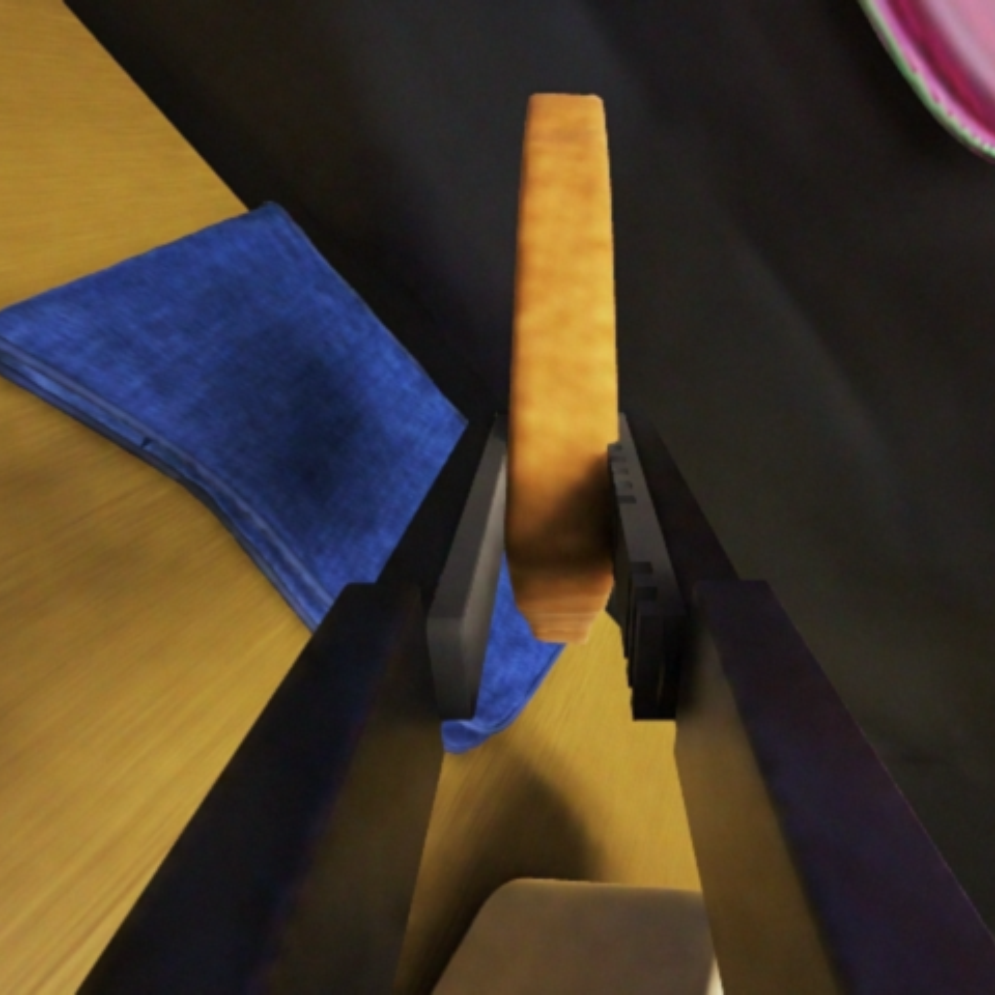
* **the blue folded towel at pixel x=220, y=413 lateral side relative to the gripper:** left
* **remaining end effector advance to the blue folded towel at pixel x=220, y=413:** 8 inches
